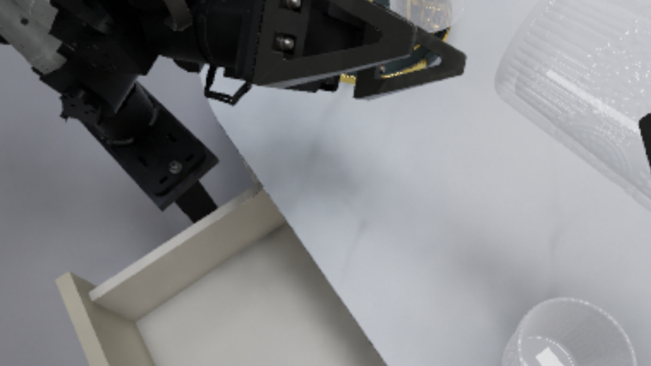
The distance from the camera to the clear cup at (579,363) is 46.1 centimetres.
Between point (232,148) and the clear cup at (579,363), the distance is 73.0 centimetres.
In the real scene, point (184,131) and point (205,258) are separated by 17.1 centimetres, point to point.
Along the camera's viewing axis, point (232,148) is 104.0 centimetres out.
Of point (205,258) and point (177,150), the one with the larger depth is point (205,258).
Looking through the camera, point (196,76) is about 112.4 centimetres away.
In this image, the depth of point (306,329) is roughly 67.1 centimetres.
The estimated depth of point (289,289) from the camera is 69.3 centimetres.
